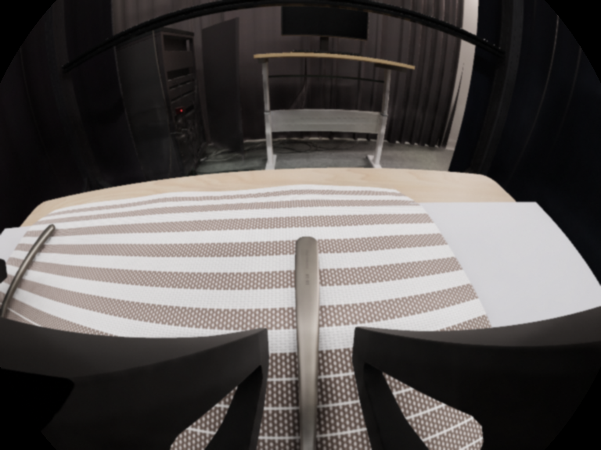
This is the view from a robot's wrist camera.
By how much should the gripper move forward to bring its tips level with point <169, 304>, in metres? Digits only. 0.032
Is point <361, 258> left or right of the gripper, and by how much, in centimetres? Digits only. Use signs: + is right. +3.2
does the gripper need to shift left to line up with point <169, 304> Yes
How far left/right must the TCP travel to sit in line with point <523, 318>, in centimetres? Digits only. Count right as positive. +13.7
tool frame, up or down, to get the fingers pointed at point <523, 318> down
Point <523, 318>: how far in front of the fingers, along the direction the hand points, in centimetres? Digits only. 1.6
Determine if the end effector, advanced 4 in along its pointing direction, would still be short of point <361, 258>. No
